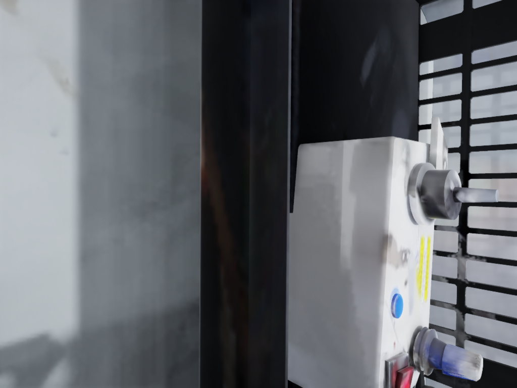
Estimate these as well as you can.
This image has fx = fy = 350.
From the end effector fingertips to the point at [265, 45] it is 0.087 m.
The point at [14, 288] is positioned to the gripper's left.
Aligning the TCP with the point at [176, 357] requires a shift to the left.
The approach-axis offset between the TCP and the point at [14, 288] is 0.041 m.
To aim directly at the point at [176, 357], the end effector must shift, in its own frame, down.
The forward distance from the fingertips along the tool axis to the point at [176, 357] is 0.069 m.
